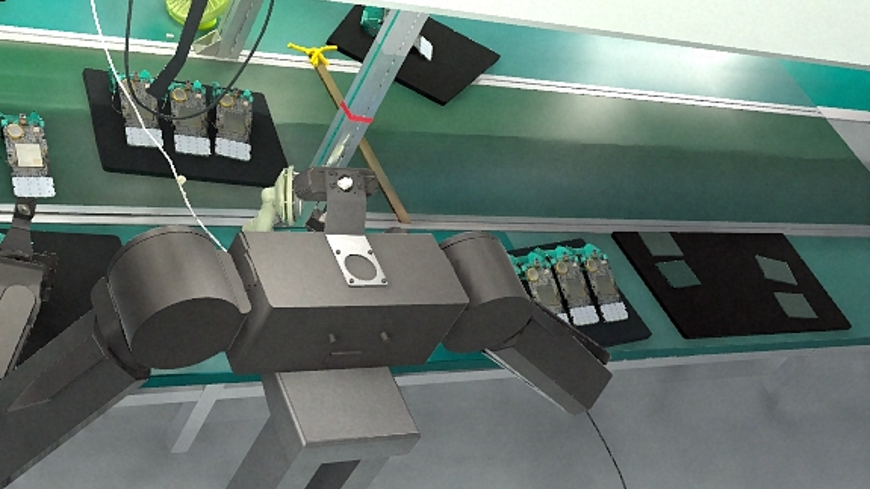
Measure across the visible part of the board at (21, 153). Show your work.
True size ≈ 6.7 cm
Edges: (7, 156), (48, 149)
Apparent size = √((48 - 7)² + (156 - 149)²) = 42 px
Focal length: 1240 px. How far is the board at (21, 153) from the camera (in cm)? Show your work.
Depth = focal length × true size / apparent size = 1240 × 6.7 / 42 = 197.8 cm
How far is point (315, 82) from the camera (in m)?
2.532
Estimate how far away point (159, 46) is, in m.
2.388
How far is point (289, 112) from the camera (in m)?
2.424
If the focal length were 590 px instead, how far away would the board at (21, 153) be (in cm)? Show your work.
Depth = focal length × true size / apparent size = 590 × 6.7 / 42 = 94.1 cm
